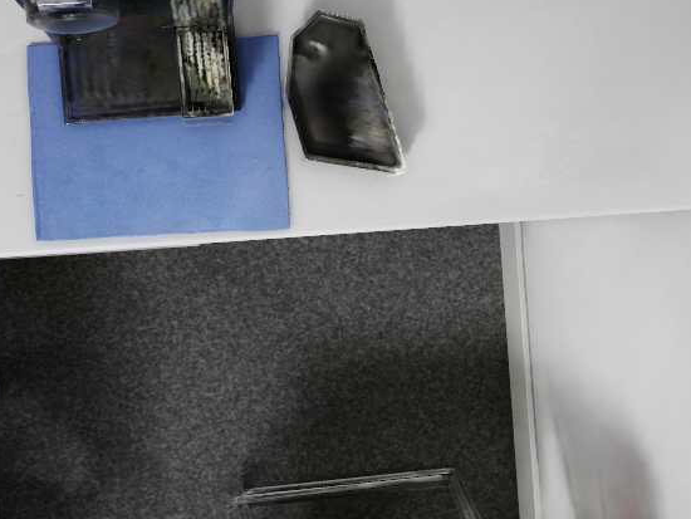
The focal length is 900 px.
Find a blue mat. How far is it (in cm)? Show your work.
Location: (138, 197)
Endpoints: (31, 143), (283, 132)
Size in pixels = √((283 − 31)² + (143 − 132)²) = 252 px
Actual size ≈ 25.2 cm
Depth = focal length × actual size ÷ size in pixels = 900 × 25.2 ÷ 252 = 90.0 cm
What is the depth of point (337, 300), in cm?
187.1
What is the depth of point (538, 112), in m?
1.009
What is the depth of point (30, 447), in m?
1.760
